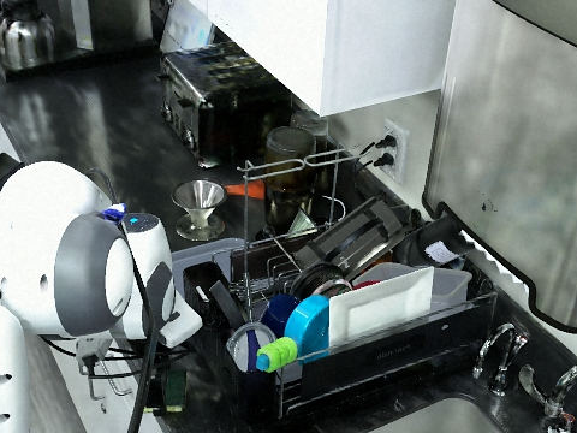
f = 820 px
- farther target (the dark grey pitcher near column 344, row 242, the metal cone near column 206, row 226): the metal cone
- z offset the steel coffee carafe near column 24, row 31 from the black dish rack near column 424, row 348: 0.89 meters
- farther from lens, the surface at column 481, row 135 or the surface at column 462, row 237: the surface at column 462, row 237
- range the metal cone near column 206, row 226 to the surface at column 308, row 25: 0.66 meters
